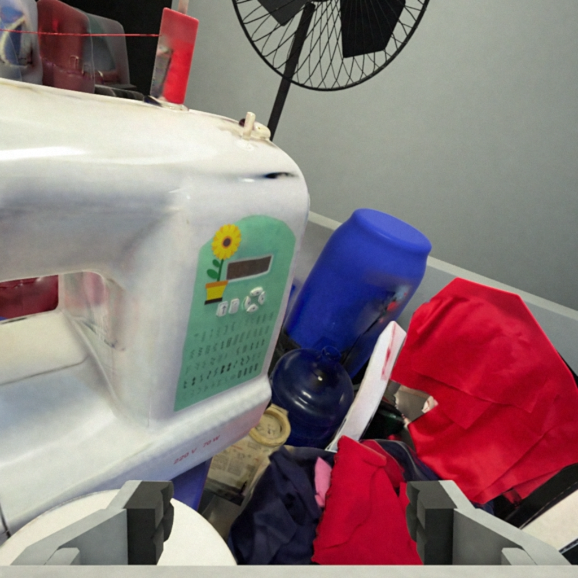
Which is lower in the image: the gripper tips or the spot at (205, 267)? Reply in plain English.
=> In the image, the gripper tips appear lower than the spot at (205, 267).
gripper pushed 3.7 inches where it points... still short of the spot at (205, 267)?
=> Yes
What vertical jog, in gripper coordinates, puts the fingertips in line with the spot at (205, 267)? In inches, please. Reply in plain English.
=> In the tool frame, the vertical correction needed to align with the spot at (205, 267) is 3.1 inches up.
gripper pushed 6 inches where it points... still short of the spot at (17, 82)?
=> No
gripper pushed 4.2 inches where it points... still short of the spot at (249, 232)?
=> Yes
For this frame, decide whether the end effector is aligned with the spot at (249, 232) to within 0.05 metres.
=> No
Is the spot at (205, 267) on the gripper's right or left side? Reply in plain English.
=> Relative to the end effector, the spot at (205, 267) falls on the left.
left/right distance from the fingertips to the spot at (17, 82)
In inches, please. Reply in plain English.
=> For the fingers to line up with the spot at (17, 82), the hand should shift 6.8 inches to the left.
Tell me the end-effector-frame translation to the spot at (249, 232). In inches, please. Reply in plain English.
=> In the end effector's own frame, reaching the spot at (249, 232) takes a move of 1.2 inches to the left, 4.1 inches up and 6.3 inches forward.
